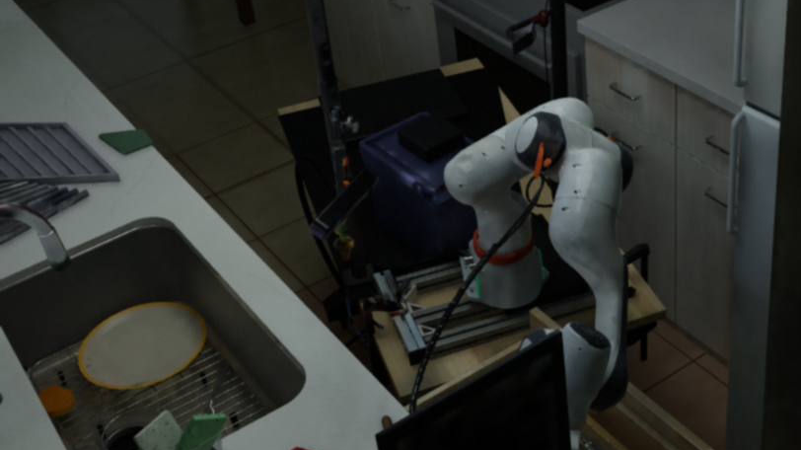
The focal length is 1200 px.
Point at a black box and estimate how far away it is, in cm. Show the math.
Position in the image: (432, 135)
Opposite edges: (406, 149), (454, 126)
Apparent span = √((454 − 406)² + (149 − 126)²) = 53 px
True span ≈ 12.1 cm
Distance = focal length × true span / apparent span = 1200 × 12.1 / 53 = 274.0 cm
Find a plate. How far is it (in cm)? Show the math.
Position in the image: (158, 350)
Opposite edges: (78, 367), (205, 325)
Apparent span = √((205 − 78)² + (367 − 325)²) = 134 px
True span ≈ 27.2 cm
Distance = focal length × true span / apparent span = 1200 × 27.2 / 134 = 243.6 cm
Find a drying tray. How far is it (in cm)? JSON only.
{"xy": [41, 144], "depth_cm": 294.8}
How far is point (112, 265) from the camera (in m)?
2.66
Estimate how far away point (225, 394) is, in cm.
253.6
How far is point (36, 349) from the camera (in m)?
2.62
